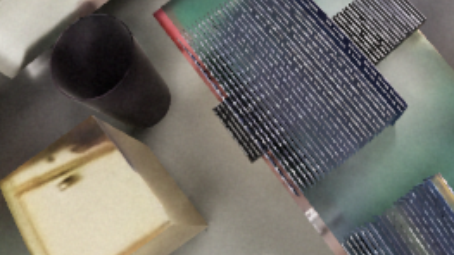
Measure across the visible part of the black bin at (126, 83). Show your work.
Actual size ≈ 21.9 cm
Edge pixels: (74, 100), (144, 52)
Apparent size = √((144 - 74)² + (100 - 52)²) = 85 px
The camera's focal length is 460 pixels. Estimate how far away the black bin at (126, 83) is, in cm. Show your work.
Depth = focal length · actual size / apparent size = 460 · 21.9 / 85 = 118.5 cm
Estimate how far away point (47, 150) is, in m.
1.05
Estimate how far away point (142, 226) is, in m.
0.93
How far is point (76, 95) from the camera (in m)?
1.20
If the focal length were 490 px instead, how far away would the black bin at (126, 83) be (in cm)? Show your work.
Depth = focal length · actual size / apparent size = 490 · 21.9 / 85 = 126.2 cm
